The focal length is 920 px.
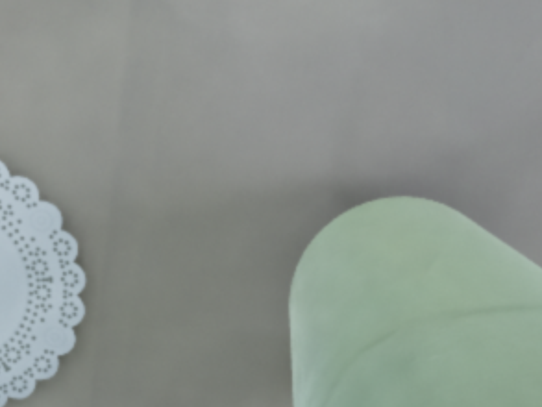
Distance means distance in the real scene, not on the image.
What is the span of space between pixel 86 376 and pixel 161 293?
0.04m

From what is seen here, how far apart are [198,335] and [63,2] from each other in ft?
0.40

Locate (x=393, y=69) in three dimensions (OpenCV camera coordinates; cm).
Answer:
(4.0, -4.4, 30.7)

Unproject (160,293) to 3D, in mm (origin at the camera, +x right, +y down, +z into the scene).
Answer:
(-39, 31, 321)

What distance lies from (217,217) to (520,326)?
0.17 m

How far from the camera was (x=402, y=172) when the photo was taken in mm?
315

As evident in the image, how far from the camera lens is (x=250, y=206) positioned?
0.32m

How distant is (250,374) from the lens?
33.0 cm

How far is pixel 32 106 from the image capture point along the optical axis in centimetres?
30.3

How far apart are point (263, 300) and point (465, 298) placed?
0.16m

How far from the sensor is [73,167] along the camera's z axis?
30.9 cm

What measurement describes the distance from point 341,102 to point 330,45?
0.063 ft

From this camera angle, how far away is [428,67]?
307 mm

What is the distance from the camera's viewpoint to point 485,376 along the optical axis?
5.43 inches

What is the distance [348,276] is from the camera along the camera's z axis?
21.8 cm

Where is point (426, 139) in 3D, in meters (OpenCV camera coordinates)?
(0.053, -0.022, 0.313)

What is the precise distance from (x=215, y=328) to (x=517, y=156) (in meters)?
0.12

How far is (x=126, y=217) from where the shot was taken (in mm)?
314
